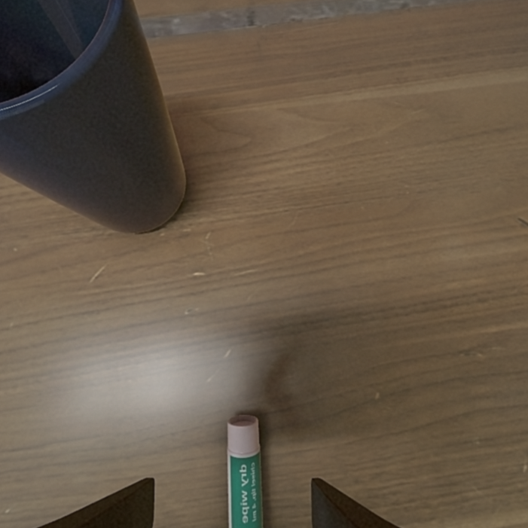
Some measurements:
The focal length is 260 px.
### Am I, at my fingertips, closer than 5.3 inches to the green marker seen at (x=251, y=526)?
Yes

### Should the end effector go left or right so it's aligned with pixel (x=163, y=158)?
Hmm, left.

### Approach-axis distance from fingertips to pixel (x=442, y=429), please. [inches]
2.9 inches ahead.

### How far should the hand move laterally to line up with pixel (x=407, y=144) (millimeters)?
115 millimeters to the right, approximately.

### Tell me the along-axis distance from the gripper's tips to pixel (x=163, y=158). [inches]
Pixel (x=163, y=158): 1.3 inches.

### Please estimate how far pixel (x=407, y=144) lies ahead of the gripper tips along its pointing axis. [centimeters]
Roughly 9.0 centimeters.

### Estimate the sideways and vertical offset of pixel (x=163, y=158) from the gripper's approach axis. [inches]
Aligning the claw with pixel (x=163, y=158) in the gripper frame takes 1.4 inches to the left and 5.0 inches up.

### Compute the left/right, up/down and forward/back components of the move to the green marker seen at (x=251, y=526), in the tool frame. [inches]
Shift 0.2 inches to the right, 2.0 inches down and 2.1 inches forward.

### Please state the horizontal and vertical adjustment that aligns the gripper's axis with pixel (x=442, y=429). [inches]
To line the gripper up with pixel (x=442, y=429) in its own frame, it should move 4.7 inches to the right and 0.6 inches down.

